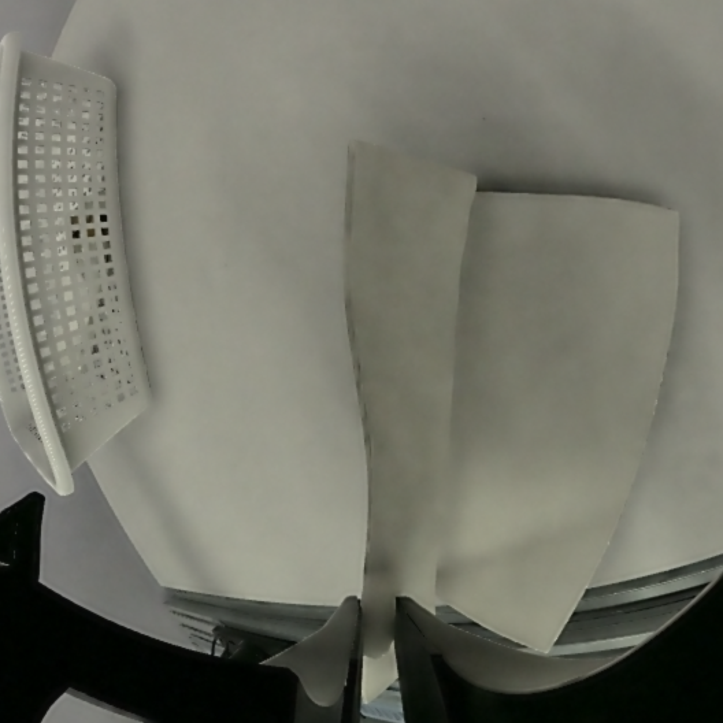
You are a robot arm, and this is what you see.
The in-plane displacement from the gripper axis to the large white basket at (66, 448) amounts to 20.3 centimetres left and 2.9 centimetres down.
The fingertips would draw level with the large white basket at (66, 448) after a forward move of 11.2 centimetres.
